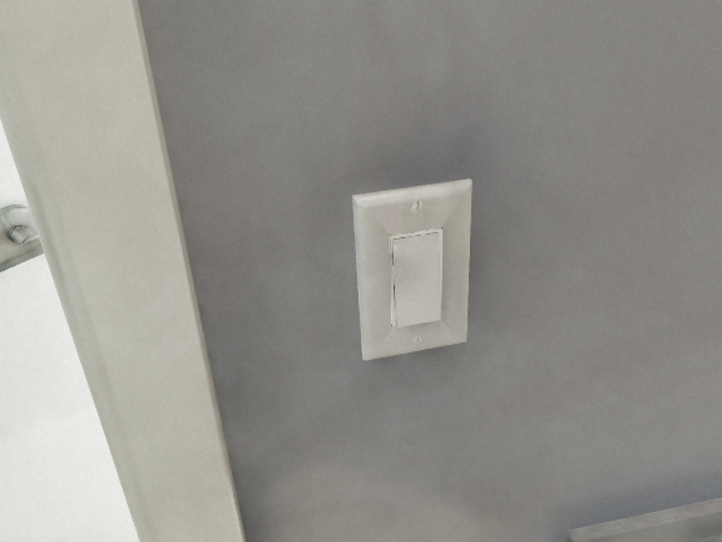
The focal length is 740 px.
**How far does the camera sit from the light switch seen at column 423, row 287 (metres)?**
approximately 0.459 metres

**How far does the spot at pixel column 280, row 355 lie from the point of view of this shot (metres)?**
approximately 0.473 metres

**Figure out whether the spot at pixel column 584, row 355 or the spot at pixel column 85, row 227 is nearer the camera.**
the spot at pixel column 85, row 227

